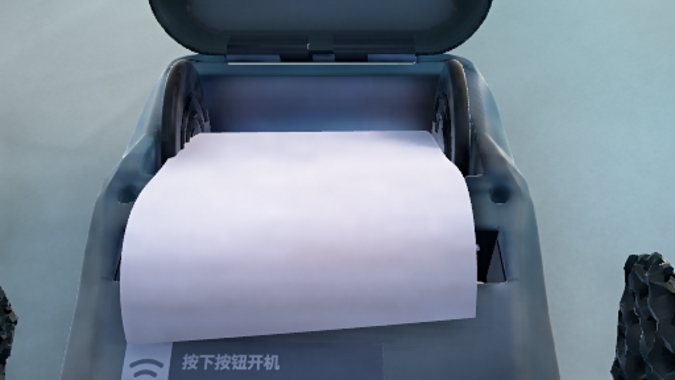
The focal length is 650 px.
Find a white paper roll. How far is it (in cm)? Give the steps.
Pixel: (298, 219)
Edges: (124, 242), (473, 217)
Size in pixels = √((473 - 124)² + (242 - 217)²) = 350 px
True size ≈ 5.6 cm
Distance from the camera = focal length · true size / size in pixels = 650 · 5.6 / 350 = 10.4 cm
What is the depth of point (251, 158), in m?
0.132
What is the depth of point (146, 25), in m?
0.246
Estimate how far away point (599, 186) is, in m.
0.188
